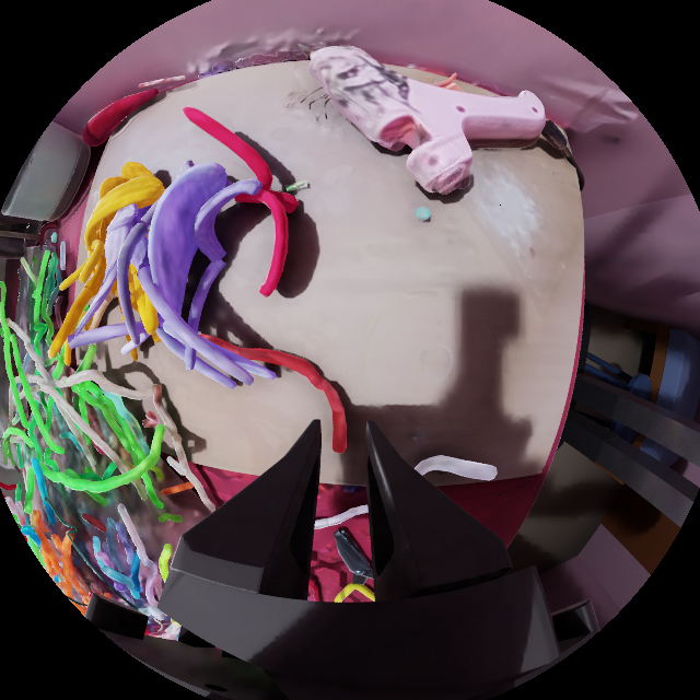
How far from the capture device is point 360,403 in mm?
125

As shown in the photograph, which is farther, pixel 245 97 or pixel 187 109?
pixel 245 97

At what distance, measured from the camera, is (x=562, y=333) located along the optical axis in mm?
121

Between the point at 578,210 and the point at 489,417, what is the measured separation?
0.497ft

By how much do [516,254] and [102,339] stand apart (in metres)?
0.21

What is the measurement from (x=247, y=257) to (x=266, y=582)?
122 millimetres

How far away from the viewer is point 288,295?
115 mm

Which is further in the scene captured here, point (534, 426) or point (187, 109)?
point (534, 426)

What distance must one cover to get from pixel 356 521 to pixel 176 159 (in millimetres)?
252

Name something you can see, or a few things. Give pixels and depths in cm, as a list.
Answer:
- curved purple strand (148, 281): 7.9 cm
- red wavy strand (306, 372): 11.5 cm
- pink glue gun (427, 128): 7.5 cm

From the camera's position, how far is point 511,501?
148 mm

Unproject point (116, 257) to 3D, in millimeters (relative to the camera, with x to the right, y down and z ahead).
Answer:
(-104, -41, 77)

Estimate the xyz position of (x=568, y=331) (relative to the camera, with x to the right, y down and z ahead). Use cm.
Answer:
(13.6, -1.1, 12.1)

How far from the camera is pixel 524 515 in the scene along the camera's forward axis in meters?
0.15

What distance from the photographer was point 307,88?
3.66 inches

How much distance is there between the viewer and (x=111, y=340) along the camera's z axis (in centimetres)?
11.6

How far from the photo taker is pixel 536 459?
137 mm
